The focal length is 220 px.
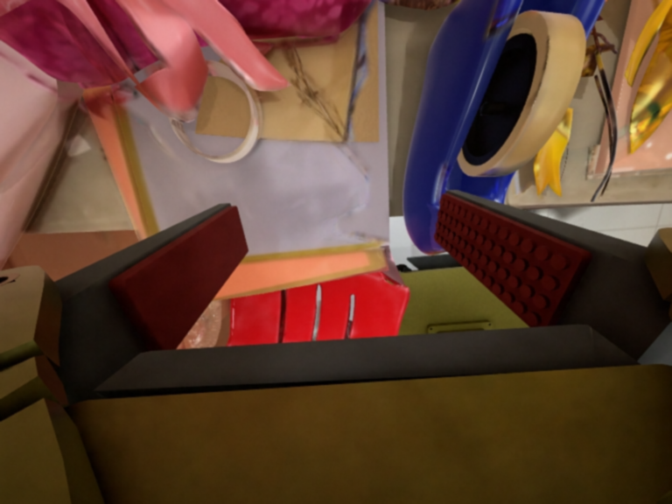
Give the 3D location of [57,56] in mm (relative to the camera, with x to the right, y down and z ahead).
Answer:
(-205, -144, 158)

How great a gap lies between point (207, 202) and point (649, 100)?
1.466 feet

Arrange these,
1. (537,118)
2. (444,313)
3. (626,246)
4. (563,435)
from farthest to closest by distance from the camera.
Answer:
(444,313)
(537,118)
(626,246)
(563,435)

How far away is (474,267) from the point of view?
0.230 feet

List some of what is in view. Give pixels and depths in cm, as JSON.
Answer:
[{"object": "tape roll", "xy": [243, 150], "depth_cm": 21.1}, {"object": "orange sheet", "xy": [317, 267], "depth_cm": 26.2}]

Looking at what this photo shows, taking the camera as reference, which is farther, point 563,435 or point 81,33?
point 81,33

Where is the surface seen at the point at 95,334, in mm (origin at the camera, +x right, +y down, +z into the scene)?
(-42, 14, 37)

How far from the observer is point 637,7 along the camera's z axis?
0.192 m

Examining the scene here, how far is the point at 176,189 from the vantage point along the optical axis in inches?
9.48

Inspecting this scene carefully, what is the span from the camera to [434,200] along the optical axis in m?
0.179

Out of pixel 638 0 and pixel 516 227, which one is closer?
pixel 516 227

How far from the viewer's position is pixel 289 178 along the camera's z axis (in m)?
0.234

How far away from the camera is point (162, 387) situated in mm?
21

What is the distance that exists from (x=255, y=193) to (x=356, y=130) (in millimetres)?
126

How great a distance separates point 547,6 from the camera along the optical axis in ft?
0.487

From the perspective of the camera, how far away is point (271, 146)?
22.7cm

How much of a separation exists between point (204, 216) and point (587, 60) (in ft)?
0.945

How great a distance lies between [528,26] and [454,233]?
141mm
